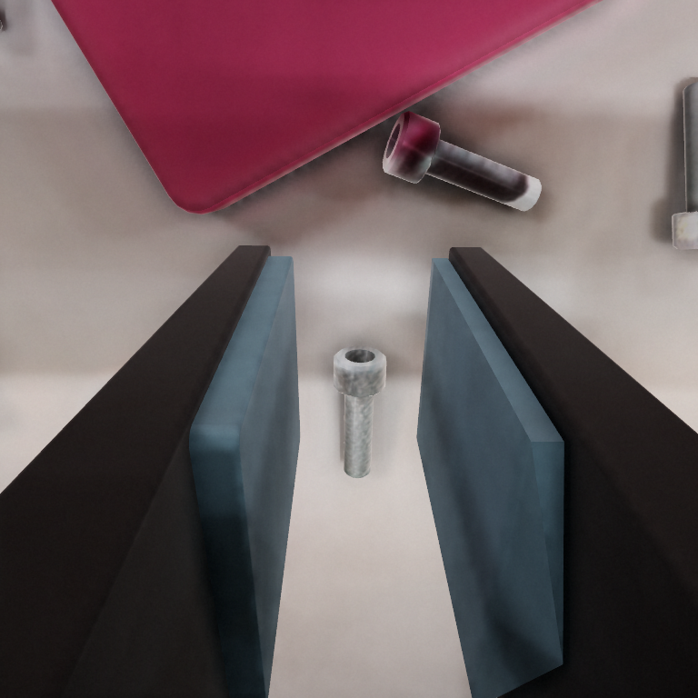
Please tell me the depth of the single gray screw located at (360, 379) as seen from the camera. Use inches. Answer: 3.5
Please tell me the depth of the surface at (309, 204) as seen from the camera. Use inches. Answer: 3.5
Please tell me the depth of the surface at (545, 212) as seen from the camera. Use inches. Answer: 3.5
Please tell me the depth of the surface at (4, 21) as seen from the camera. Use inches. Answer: 3.1
